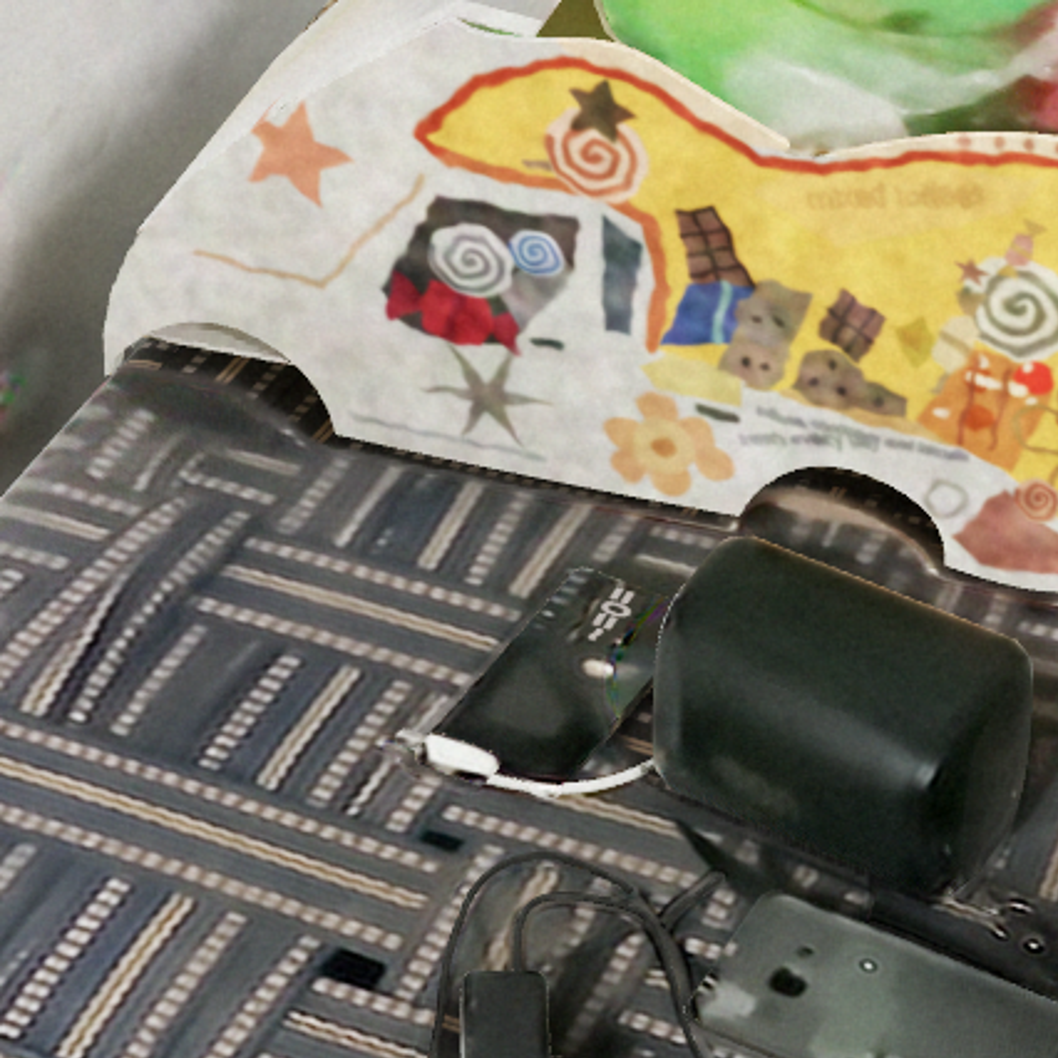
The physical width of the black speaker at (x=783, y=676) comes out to 0.09m.
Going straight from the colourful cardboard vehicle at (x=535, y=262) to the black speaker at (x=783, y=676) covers 0.22m.
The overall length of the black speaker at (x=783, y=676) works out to 0.14m.
